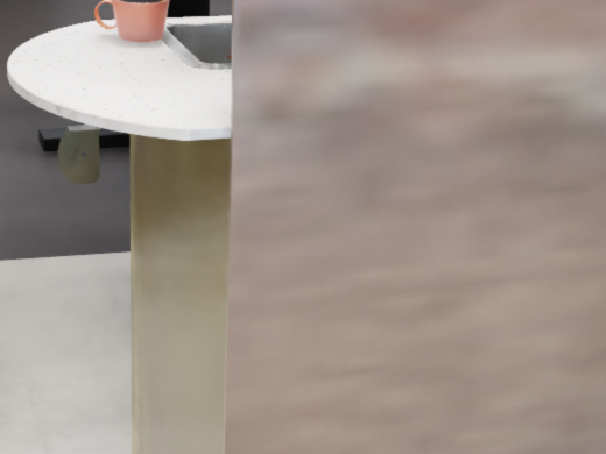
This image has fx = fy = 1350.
Along the camera's viewing axis, the spot at pixel (389, 78) is 1.1 m out.
The estimated depth of the spot at pixel (30, 208) from the camera is 2.4 m.
The vector from the spot at pixel (389, 78) to the spot at pixel (511, 259) has a length of 0.2 m.
